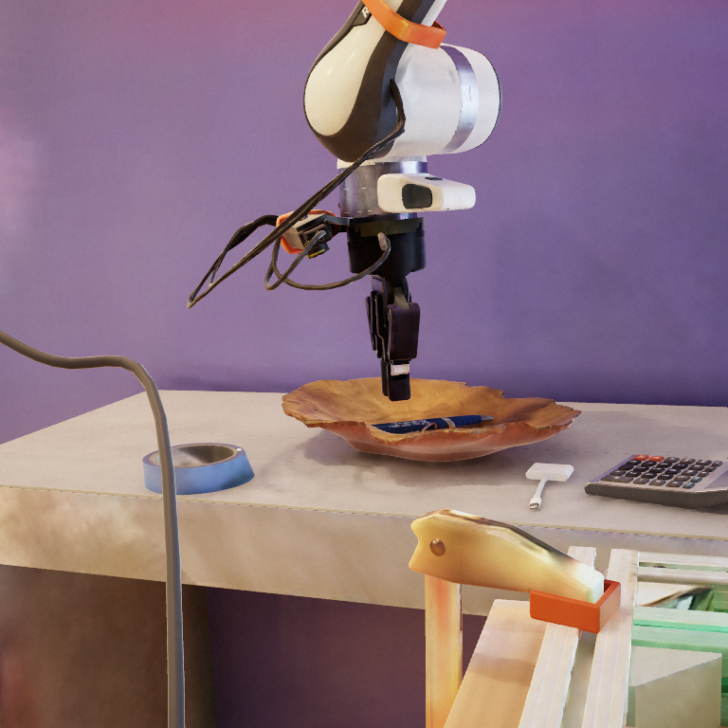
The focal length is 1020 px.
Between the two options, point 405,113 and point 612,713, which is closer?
point 612,713

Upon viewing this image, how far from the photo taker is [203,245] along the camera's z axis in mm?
1362

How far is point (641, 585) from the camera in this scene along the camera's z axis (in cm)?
52.2

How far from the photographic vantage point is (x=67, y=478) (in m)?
0.997

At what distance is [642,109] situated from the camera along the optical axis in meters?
1.156

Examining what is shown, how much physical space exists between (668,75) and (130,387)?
813 mm

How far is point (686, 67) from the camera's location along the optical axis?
1.134m

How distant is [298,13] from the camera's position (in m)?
1.263

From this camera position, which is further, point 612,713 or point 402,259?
point 402,259

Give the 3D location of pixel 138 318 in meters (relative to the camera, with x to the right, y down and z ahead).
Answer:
(-0.311, -0.062, 1.415)

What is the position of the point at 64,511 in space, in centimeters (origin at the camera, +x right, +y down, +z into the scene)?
(-28.2, 13.9, 96.5)

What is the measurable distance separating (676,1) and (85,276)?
839 mm

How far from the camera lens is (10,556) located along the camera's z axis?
0.998 m

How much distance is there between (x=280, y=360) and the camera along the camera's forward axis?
135.8 centimetres

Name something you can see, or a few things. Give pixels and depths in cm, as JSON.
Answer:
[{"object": "white cable adapter", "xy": [541, 473], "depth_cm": 91.8}, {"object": "blue tape", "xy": [197, 473], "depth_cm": 92.1}, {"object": "grey calculator", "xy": [700, 485], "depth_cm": 82.6}]

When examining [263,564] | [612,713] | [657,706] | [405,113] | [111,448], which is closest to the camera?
[612,713]

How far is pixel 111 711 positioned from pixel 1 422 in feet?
1.616

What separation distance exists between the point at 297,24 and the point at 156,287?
39.6cm
